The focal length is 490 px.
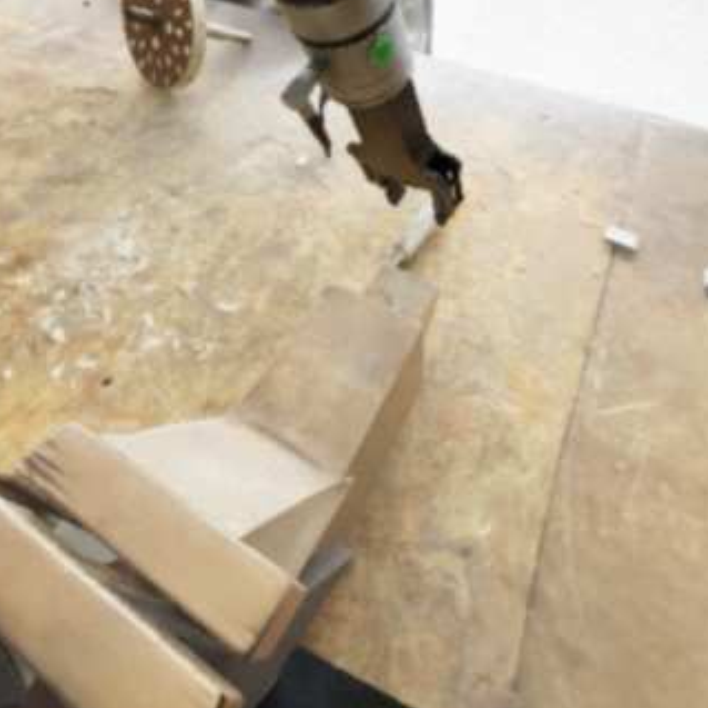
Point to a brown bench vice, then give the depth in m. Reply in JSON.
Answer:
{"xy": [211, 513], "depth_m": 0.201}

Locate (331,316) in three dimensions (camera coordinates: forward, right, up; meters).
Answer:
(0.291, -0.006, 0.029)

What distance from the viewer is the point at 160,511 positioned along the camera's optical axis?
196 mm

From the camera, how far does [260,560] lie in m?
0.184

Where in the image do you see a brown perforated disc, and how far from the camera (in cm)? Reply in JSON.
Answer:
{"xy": [152, 29], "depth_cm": 49.6}

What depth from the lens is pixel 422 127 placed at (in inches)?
11.77

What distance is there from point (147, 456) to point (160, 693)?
0.258 ft

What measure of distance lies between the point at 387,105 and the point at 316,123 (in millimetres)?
48

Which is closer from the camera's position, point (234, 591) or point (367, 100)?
point (234, 591)

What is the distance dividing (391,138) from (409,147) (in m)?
0.013

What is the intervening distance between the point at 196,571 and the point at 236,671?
80 millimetres

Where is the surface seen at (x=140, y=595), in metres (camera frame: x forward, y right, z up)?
(0.232, -0.077, -0.089)

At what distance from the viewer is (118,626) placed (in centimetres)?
18.2

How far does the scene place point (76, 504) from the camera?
201 mm

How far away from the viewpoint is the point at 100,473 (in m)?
0.205

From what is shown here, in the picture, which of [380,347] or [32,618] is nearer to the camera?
[32,618]

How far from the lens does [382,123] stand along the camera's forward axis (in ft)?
0.939

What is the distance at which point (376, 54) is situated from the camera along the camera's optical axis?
22.3 cm
